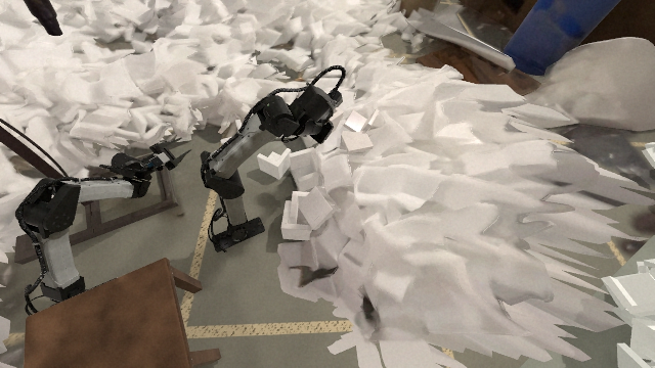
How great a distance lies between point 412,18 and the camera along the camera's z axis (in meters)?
1.967

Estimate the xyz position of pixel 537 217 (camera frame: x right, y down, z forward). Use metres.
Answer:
(0.726, 0.115, 0.841)

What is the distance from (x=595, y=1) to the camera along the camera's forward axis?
55.54 inches

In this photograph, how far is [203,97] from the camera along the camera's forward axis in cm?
125.6

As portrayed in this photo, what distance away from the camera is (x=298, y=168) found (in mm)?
1164

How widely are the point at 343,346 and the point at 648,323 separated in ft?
2.899

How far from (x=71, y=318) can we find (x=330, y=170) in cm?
77.4

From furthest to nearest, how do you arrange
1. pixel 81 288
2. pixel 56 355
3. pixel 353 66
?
pixel 353 66 → pixel 81 288 → pixel 56 355

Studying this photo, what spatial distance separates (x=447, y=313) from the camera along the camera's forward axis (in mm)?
650

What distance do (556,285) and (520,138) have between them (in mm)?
521

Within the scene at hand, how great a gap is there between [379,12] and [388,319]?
7.093 ft

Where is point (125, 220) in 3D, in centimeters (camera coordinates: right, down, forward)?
(-79.3, 14.2, 95.5)

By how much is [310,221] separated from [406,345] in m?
0.474

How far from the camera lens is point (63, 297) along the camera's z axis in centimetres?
71.2

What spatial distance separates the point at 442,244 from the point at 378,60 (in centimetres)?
120.3

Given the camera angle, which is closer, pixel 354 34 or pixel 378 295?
pixel 378 295

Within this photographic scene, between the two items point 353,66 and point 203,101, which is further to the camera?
point 353,66

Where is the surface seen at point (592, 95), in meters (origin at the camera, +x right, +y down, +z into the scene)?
(1.669, -0.558, 1.536)

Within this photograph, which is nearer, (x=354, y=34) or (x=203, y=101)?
(x=203, y=101)

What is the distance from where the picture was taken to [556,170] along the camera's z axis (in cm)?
85.5

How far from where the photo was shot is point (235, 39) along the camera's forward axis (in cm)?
154.9

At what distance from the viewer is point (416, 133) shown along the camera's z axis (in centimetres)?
92.6

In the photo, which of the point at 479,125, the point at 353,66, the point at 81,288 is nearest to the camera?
the point at 81,288
